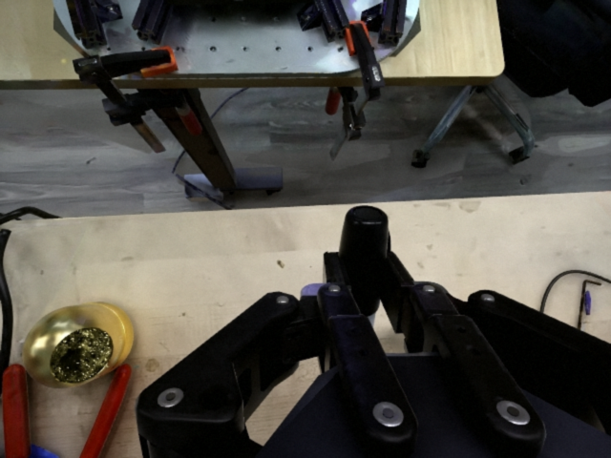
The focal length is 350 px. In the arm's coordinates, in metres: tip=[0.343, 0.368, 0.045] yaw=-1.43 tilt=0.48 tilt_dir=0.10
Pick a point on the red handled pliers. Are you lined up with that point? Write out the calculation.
Red handled pliers: at (17, 431)
Spot straight below the gripper: (356, 269)
Error right in the image ≈ -0.265 m
Error up in the image ≈ -0.136 m
Image right, in the arm's axes = (cos(yaw), sin(yaw)) = (cos(-1.43), sin(-1.43)) = (0.140, -0.990)
Image up, in the arm's axes = (-sin(yaw), cos(yaw)) = (0.990, 0.140)
Move = error right · image right + error up · image up = -0.265 · (0.140, -0.990) + (-0.136) · (0.990, 0.140) = (-0.172, 0.243) m
Target = tip + move = (0.343, 0.368) + (-0.172, 0.243) = (0.171, 0.611) m
Distance to move = √((-0.172)² + 0.243²) = 0.298 m
Lined up (within 0.02 m)? 0.298 ≥ 0.02, so no
